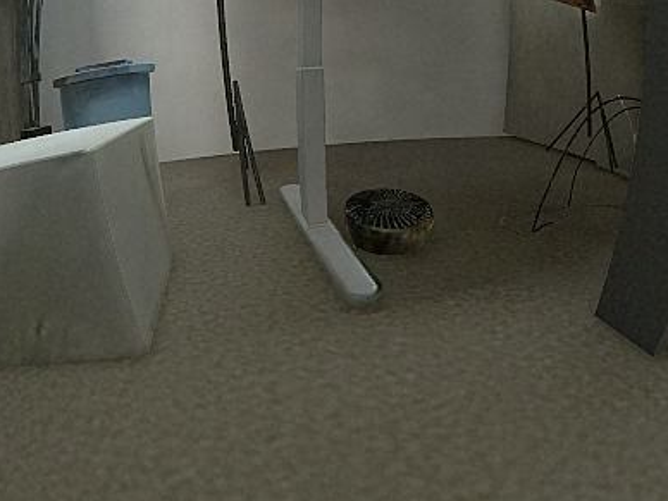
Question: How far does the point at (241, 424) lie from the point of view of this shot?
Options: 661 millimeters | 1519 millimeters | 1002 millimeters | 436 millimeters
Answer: 436 millimeters

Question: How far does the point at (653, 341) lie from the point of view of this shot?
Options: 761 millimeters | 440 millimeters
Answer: 440 millimeters

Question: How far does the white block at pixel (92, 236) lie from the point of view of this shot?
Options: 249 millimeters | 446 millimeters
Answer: 446 millimeters

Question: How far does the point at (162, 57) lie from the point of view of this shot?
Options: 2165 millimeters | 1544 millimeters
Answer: 1544 millimeters

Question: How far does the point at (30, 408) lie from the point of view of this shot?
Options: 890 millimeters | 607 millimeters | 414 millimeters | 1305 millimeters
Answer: 414 millimeters

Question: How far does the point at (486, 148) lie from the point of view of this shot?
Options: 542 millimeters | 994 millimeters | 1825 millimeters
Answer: 1825 millimeters

